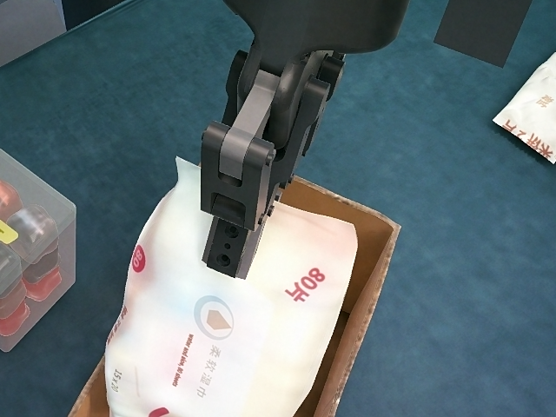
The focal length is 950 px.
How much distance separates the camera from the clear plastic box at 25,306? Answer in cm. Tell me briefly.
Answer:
66.3 centimeters from the camera.
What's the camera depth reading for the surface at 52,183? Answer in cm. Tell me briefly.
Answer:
Approximately 76.5 centimeters.
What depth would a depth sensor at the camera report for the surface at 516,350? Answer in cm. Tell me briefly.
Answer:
The surface at 516,350 sits about 73.2 centimeters away.
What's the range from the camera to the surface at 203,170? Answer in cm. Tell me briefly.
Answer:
Depth: 35.9 centimeters.
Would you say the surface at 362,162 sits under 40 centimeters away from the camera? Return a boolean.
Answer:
False
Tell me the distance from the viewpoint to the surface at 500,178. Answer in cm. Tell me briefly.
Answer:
80.5 centimeters or so.
